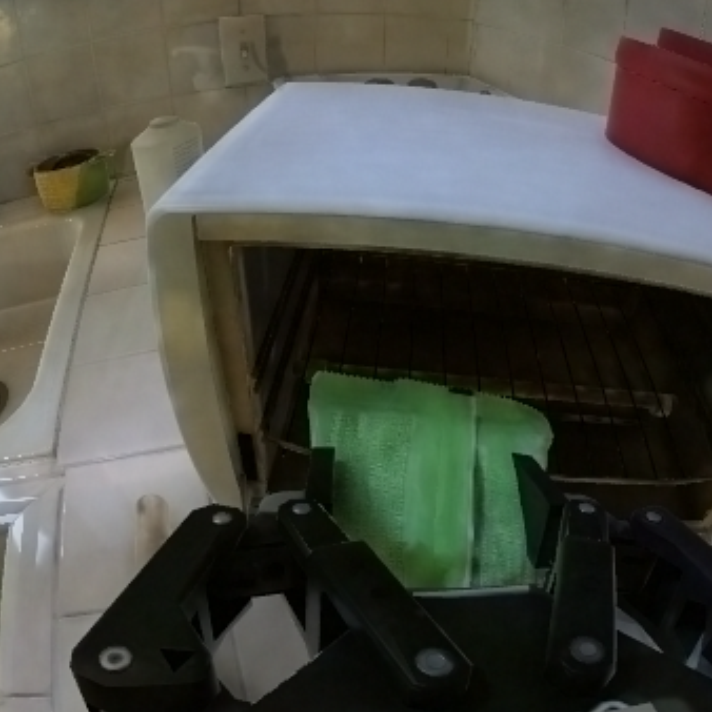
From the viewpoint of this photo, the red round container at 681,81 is 0.18 m away.
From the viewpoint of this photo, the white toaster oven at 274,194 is 0.16 m away.
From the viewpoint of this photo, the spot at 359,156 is 0.19 m away.
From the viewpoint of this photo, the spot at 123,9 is 0.56 m away.
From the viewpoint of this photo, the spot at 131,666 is 0.06 m away.
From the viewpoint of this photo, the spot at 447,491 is 0.15 m away.
